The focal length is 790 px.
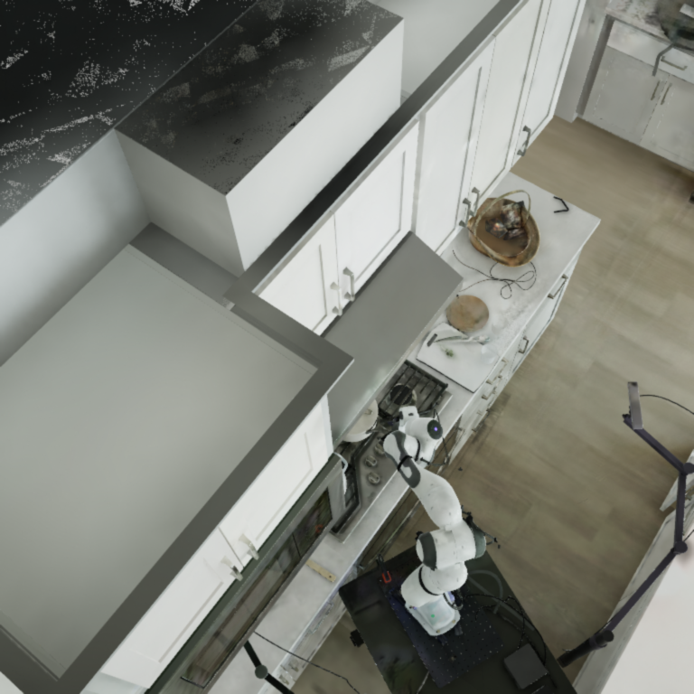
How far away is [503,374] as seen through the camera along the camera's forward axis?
3862 millimetres

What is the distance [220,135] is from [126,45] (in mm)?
348

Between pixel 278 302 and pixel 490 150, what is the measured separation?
1.22m

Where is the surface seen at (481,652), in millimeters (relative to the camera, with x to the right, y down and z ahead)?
(506, 1154, 2971)

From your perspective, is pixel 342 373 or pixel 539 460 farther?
pixel 539 460

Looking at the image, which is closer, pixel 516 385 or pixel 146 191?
pixel 146 191

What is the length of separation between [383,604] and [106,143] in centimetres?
212.9

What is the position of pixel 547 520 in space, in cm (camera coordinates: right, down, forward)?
(100.6, 87.4, 395.8)

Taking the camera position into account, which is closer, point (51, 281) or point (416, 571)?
point (51, 281)

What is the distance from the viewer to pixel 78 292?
1.80m

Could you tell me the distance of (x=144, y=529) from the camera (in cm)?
154.2

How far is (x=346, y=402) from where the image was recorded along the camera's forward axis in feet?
7.63

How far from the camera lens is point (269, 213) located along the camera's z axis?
1.71 m

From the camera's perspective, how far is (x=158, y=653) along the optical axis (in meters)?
1.74

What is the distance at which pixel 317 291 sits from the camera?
2.15 metres

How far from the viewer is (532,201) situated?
12.218 ft

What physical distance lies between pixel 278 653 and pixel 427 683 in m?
0.58
